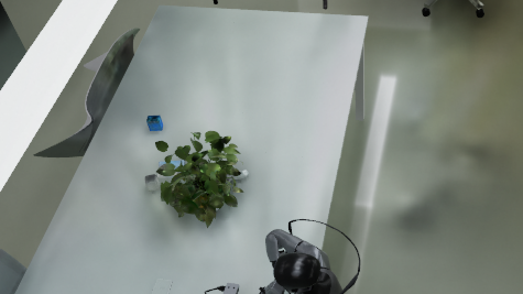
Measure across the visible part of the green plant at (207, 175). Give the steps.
True size ~ 37.3 cm
Edges: (174, 209), (237, 146)
Size in pixels = sqrt((237 - 174)**2 + (209 - 146)**2) = 89 px
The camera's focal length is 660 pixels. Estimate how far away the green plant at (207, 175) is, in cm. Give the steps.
Distance = focal length * true size / size in pixels = 660 * 37.3 / 89 = 276.6 cm
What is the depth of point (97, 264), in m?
2.682
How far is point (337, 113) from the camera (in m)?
3.086
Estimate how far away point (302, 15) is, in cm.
355.4
